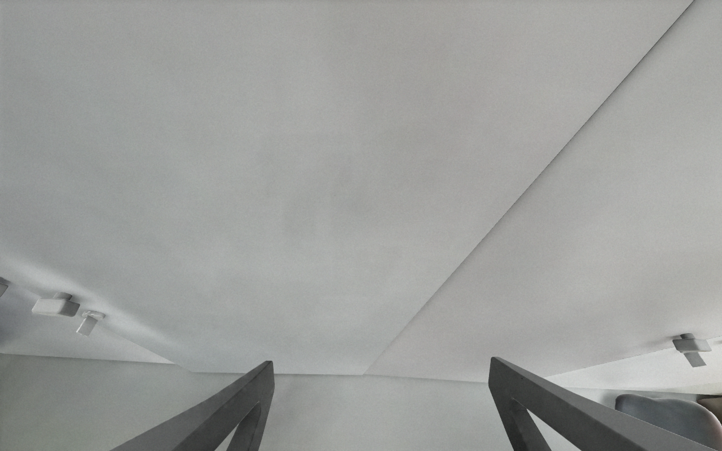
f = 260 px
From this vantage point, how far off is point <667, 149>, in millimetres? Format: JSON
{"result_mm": 131}
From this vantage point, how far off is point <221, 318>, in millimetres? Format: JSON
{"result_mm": 320}
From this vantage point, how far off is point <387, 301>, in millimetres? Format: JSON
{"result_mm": 282}
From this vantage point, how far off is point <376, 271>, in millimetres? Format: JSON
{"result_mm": 229}
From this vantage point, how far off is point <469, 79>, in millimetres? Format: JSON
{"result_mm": 104}
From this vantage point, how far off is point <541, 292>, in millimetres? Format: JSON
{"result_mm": 262}
